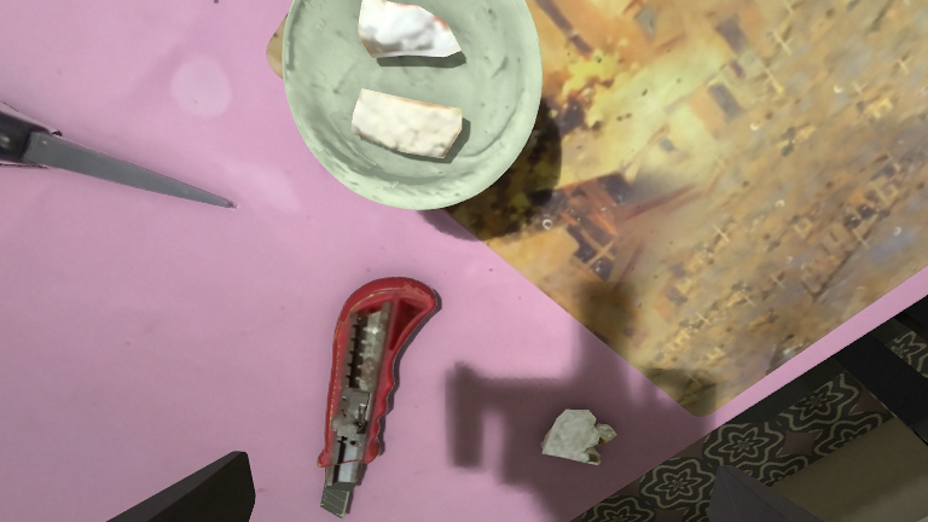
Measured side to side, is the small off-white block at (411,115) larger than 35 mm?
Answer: no
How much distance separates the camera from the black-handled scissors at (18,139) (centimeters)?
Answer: Roughly 22.7 cm from the viewpoint.
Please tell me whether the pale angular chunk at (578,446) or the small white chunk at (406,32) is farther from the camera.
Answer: The pale angular chunk is further.
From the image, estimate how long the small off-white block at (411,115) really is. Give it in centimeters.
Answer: I make the small off-white block at (411,115) about 3.3 cm.
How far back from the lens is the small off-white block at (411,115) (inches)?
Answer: I'd estimate 5.9 in.
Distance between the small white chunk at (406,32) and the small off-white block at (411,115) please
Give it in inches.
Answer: The distance is about 0.9 in.
